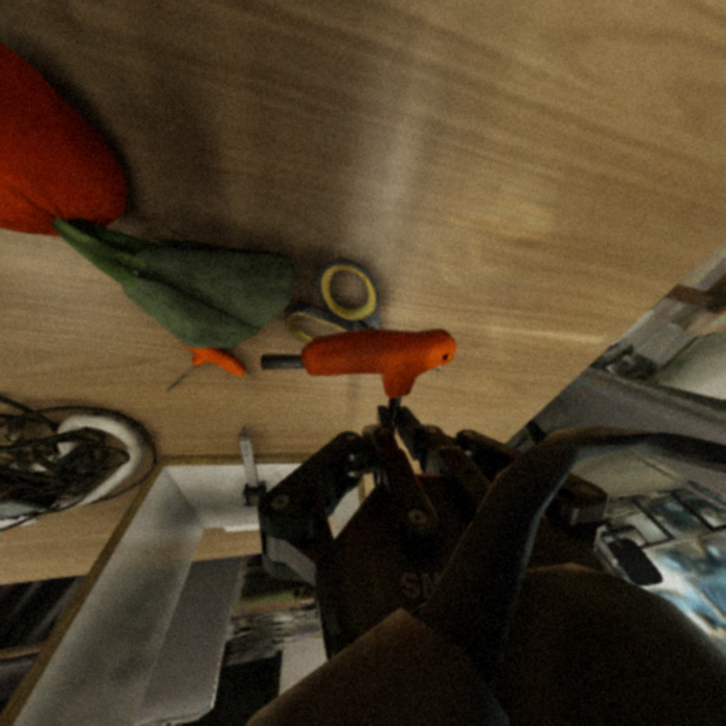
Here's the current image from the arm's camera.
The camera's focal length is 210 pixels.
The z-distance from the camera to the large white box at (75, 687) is 21 cm.
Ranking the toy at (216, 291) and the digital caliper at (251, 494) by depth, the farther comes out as the digital caliper.
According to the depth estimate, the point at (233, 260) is 14 cm from the camera.
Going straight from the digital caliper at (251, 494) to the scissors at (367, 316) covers 38 cm.
